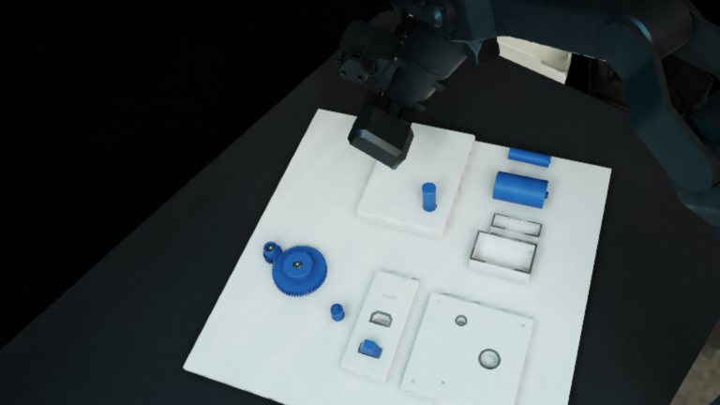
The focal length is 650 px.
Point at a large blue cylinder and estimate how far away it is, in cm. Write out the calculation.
Location: (529, 186)
Edges: (494, 184), (547, 195)
Size in pixels = sqrt((547 - 494)**2 + (195 - 184)**2) = 54 px
Real size ~ 6.0 cm
Depth = focal length * real size / size in pixels = 650 * 6.0 / 54 = 72.2 cm
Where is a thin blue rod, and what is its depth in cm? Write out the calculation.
Location: (523, 156)
Edges: (508, 152), (550, 161)
Size in pixels = sqrt((550 - 508)**2 + (161 - 152)**2) = 43 px
Real size ~ 5.0 cm
Depth = focal length * real size / size in pixels = 650 * 5.0 / 43 = 75.6 cm
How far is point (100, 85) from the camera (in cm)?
115.4
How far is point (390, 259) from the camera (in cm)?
73.7
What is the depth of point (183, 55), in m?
1.28
